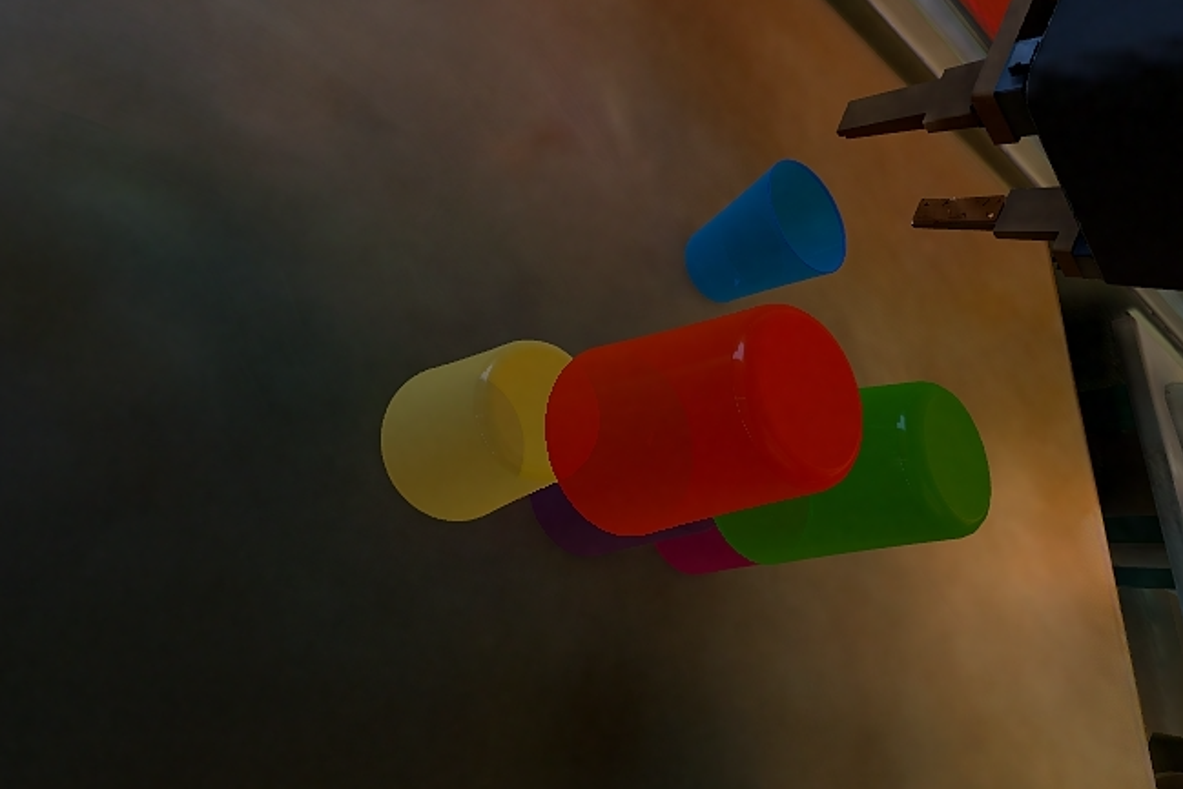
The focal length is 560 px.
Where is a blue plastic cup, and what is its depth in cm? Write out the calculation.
Pixel: (781, 217)
Edges: (731, 202), (799, 282)
Size in pixels = sqrt((799 - 731)^2 + (282 - 202)^2) = 105 px
Real size ≈ 6.9 cm
Depth = focal length * real size / size in pixels = 560 * 6.9 / 105 = 36.8 cm
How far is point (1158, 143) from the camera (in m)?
0.153
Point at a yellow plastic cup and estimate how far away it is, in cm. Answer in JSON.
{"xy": [487, 432], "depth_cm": 20.0}
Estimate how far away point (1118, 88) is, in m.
0.143
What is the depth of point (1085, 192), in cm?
18.4
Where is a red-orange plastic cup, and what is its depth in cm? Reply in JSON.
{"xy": [797, 412], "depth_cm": 15.6}
